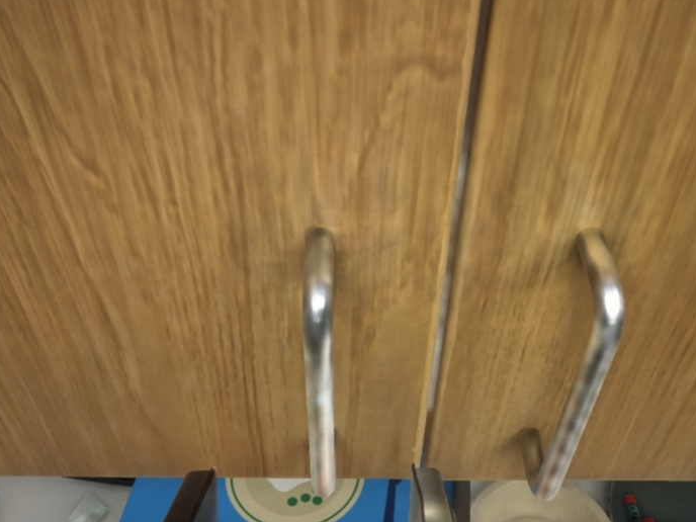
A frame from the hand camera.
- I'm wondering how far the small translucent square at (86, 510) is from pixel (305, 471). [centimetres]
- Close to 61.9 centimetres.
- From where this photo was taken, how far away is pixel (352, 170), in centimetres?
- 20.3 centimetres, roughly.
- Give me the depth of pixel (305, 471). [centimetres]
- Pixel (305, 471) sits about 31.3 centimetres away.
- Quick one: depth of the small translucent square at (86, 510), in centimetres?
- Estimated at 83.8 centimetres.
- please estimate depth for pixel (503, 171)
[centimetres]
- 20.4 centimetres.
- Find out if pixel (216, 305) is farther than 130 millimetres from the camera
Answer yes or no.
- Yes.
